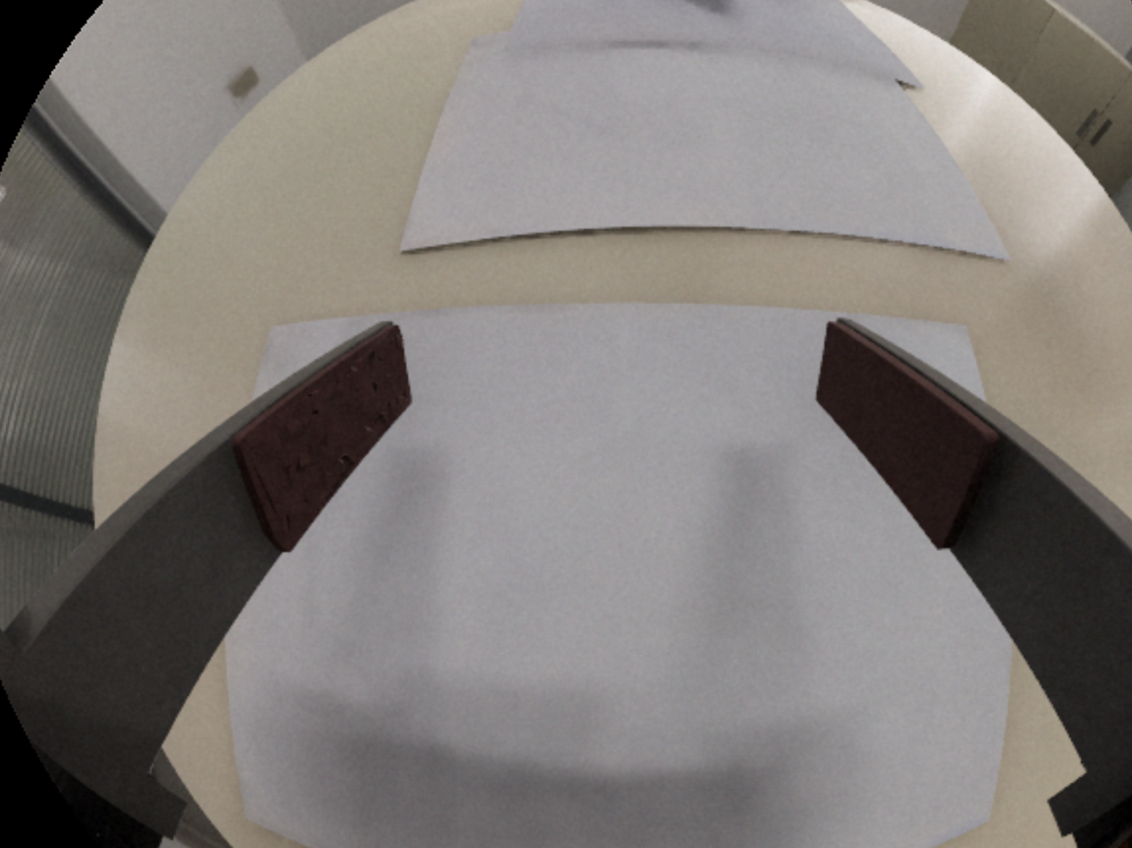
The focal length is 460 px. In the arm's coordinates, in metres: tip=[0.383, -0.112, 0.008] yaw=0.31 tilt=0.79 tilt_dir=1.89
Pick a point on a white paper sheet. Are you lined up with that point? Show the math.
White paper sheet: at (659, 0)
Where the gripper would land if it went straight down: (616, 421)
Offset right in the image ~ 0.033 m
Offset up in the image ~ 0.334 m
Image right, in the arm's axes = (cos(yaw), sin(yaw)) = (cos(0.31), sin(0.31)) = (0.952, 0.305)
Image up, in the arm's axes = (-sin(yaw), cos(yaw)) = (-0.305, 0.952)
Move = offset right * image right + offset up * image up = 0.033 * (0.952, 0.305) + 0.334 * (-0.305, 0.952) = (-0.070, 0.328) m
Goal = tip + move = (0.383, -0.112) + (-0.070, 0.328) = (0.313, 0.216) m
Length of the move = sqrt((-0.070)**2 + 0.328**2) = 0.335 m
Lined up (within 0.02 m)? 0.335 >= 0.02, so no
